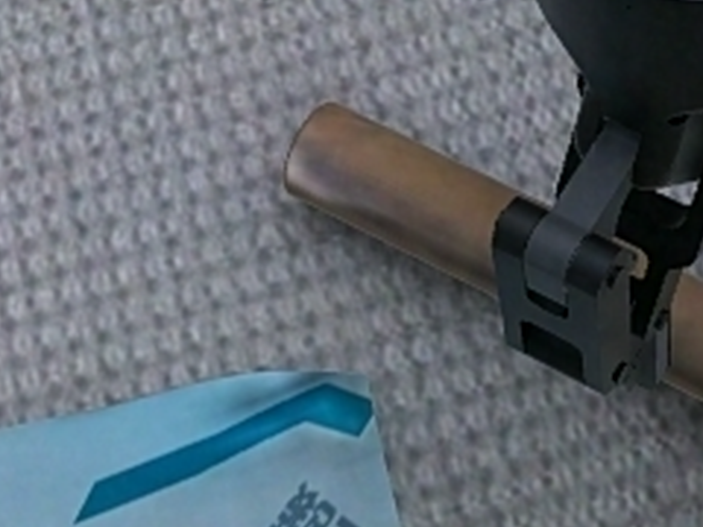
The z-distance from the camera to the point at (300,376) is 24.9 inches.
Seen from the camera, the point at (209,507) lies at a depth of 24.2 inches.
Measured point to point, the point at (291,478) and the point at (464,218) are 3.3 inches apart.
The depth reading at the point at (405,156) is 24.9 inches.
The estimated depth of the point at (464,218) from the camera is 24.5 inches.
